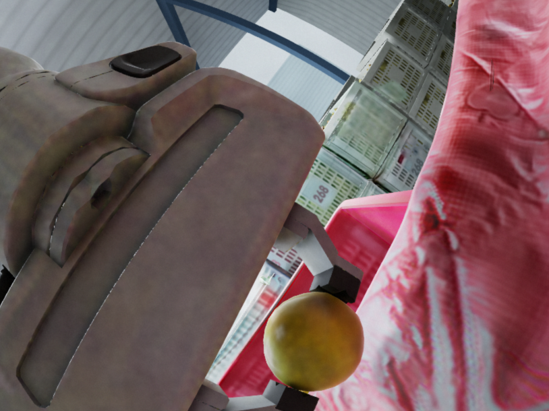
**Question:** What distance is there between the spot at x=114, y=270 and the round yellow fruit near x=319, y=337 (meters)? No need to be exact.
**Answer:** 0.07

**Question:** Depth estimate for the spot at x=400, y=259, please. In meters, please. No need to be exact.
**Answer:** 0.14

**Question:** Does the camera see the spot at x=35, y=397 at a greater distance than the spot at x=95, y=85? Write 1 for yes and 0 for no.
**Answer:** 0

**Question:** Work out how far the round yellow fruit near x=319, y=337 is from the camera's viewpoint. In meters, please. No need to be exact.
**Answer:** 0.08

